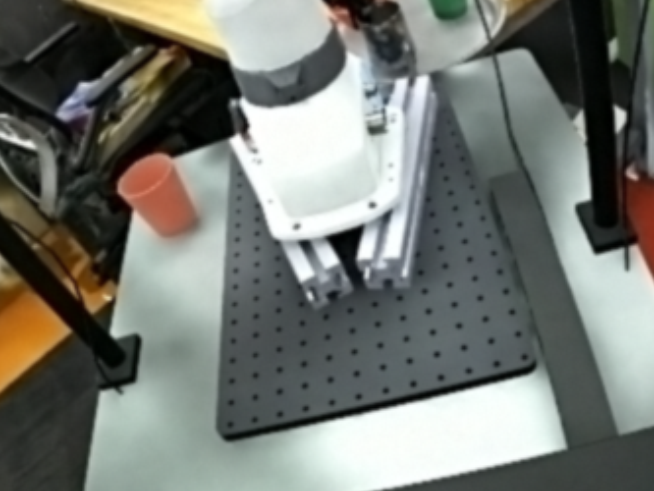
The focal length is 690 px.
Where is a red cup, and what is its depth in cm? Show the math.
Location: (167, 213)
Edges: (138, 161), (175, 235)
Apparent size = sqrt((175 - 138)^2 + (235 - 161)^2) = 83 px
Actual size: about 11.0 cm
Depth = focal length * actual size / apparent size = 690 * 11.0 / 83 = 91.4 cm
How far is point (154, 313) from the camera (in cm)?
81.8
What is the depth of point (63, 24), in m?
2.129
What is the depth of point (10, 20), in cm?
203.0
